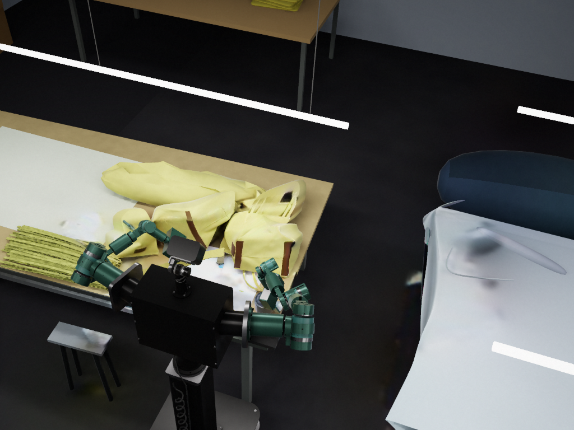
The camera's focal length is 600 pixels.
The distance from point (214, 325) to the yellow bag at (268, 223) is 1.13m.
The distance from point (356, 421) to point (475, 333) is 0.93m.
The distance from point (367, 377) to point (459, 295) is 0.88m.
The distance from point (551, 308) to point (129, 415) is 2.28m.
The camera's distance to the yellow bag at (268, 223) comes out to 3.10m.
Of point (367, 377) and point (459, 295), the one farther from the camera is point (367, 377).
